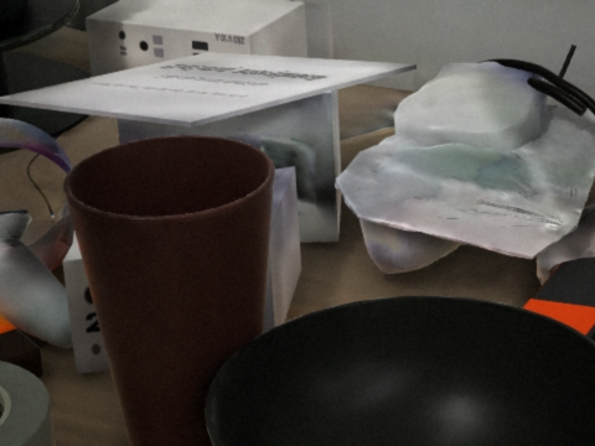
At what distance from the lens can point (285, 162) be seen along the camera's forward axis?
98.9cm

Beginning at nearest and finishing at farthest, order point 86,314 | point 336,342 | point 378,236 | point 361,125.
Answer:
point 336,342 → point 86,314 → point 378,236 → point 361,125

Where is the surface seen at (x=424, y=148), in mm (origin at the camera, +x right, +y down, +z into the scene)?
(69, -41, 974)

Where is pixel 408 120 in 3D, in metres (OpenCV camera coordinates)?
(0.062, -0.057, 0.990)

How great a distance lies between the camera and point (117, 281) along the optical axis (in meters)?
0.746

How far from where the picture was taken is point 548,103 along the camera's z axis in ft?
4.062

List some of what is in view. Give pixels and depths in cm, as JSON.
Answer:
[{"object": "plastic bag", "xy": [476, 186], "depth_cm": 94.6}]

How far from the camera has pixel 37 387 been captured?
2.537 ft

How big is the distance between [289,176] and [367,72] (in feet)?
0.376

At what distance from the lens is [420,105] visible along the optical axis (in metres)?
1.004

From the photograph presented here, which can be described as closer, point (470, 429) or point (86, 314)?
point (470, 429)

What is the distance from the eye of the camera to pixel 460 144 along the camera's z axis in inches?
38.51

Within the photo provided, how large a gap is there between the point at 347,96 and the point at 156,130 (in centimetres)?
26.0

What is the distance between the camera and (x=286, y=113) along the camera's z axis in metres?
0.977

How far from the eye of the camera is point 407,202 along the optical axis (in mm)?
928

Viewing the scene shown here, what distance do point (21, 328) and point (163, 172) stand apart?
0.152 metres

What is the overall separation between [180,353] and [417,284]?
0.229 m

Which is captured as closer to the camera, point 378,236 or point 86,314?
point 86,314
